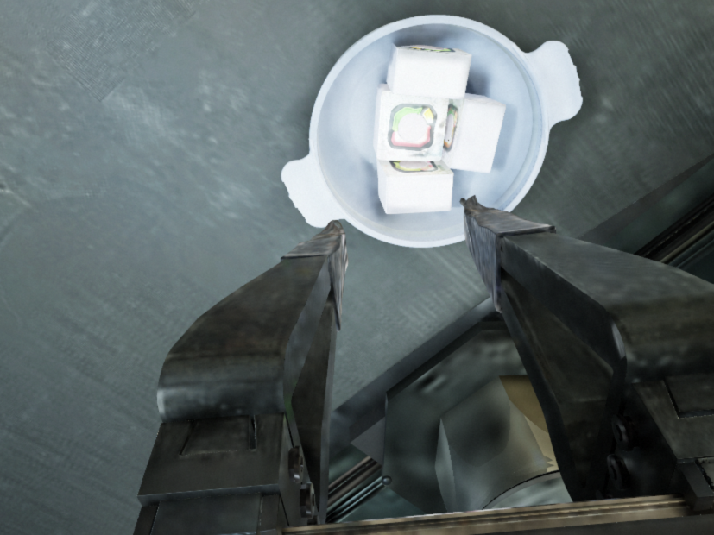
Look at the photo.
Could you estimate how far the white sushi slice located at [422, 67] is from the camera, in inches? A rough figure will do. Answer: 9 inches.
Check the distance from my fingertips to the point at [710, 139]. (in inches) A rough figure will do. Answer: 11 inches.
Is the pointing axis of your fingers within 0.5 inches of the white sushi slice located at [422, 67]? Answer: No.
